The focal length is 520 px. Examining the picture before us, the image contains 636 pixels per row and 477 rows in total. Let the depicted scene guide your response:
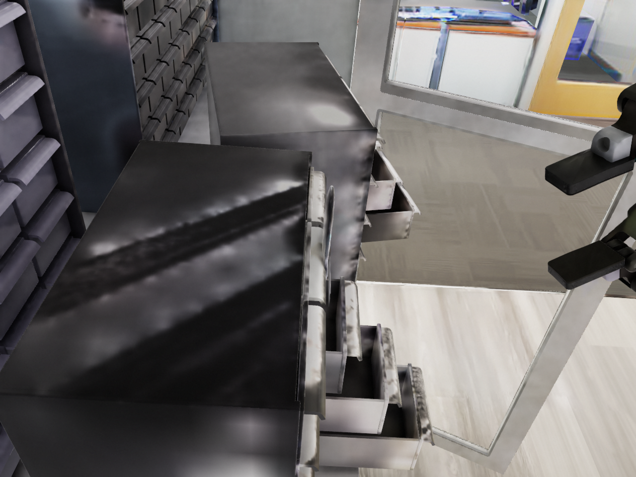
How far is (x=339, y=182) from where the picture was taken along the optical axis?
45.4 centimetres

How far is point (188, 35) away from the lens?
743mm

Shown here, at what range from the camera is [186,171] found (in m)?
0.36

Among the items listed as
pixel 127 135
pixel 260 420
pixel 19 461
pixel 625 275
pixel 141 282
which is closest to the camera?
pixel 260 420

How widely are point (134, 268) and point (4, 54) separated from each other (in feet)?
0.57

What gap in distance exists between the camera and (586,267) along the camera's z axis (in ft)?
1.02

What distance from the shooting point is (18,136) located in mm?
349

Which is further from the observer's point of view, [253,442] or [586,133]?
[586,133]

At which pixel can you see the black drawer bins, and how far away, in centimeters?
(235, 314), 25.5 centimeters

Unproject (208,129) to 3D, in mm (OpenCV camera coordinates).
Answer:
(-172, -170, 820)

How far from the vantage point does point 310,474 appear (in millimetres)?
300

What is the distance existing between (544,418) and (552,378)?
0.68 metres

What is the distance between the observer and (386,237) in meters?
0.61

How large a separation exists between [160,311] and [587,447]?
1863mm

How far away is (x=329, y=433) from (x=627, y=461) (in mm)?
1707

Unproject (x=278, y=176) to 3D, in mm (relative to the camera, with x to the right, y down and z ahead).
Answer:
(-27, -43, 360)

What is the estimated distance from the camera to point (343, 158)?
44.0 cm

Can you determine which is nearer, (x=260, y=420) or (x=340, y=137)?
(x=260, y=420)
